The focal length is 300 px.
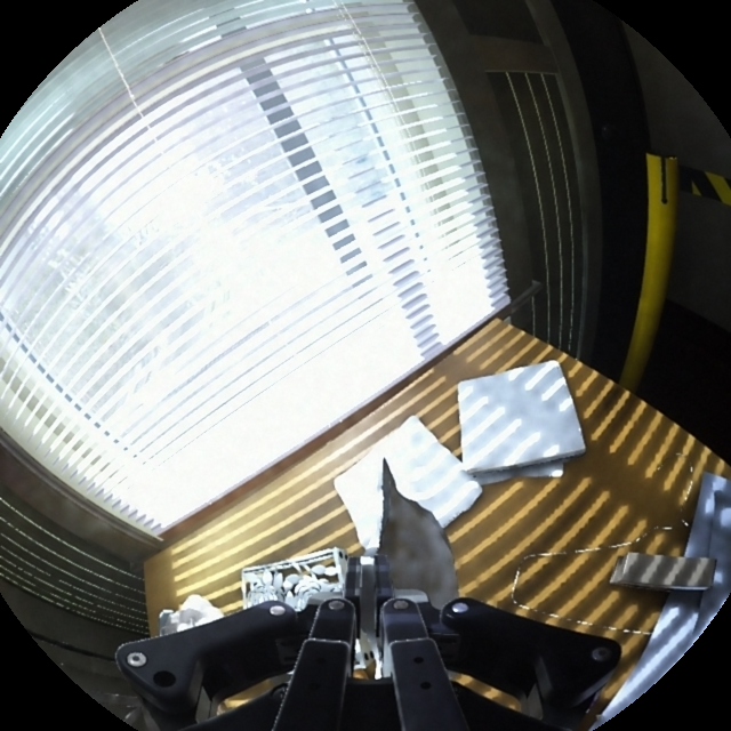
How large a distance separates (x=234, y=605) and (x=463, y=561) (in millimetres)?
338

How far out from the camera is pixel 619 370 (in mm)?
1024

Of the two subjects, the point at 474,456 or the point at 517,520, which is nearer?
the point at 517,520

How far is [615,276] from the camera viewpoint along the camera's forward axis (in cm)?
87.2

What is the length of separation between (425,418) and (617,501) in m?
0.302

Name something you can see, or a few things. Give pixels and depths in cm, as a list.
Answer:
- white metal napkin holder [251,579]: 29.9 cm
- white rectangular slab [527,404]: 36.2 cm
- small grey box [628,570]: 15.4 cm

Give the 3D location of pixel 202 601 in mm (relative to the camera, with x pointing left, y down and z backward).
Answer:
(256, 370, -311)

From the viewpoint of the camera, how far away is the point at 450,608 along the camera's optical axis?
6.8cm

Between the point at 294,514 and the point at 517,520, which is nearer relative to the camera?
the point at 517,520

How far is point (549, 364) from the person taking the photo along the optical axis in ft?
1.275

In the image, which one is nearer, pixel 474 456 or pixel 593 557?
pixel 593 557

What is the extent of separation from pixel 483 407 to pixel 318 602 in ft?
1.181

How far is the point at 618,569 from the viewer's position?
0.569 feet

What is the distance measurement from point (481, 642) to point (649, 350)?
80.4 centimetres

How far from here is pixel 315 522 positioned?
382 mm

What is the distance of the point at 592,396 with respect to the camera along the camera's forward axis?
0.338 meters

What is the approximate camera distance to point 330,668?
0.042 meters

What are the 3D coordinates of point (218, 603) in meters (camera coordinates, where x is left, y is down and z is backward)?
(0.229, 0.372, -0.317)
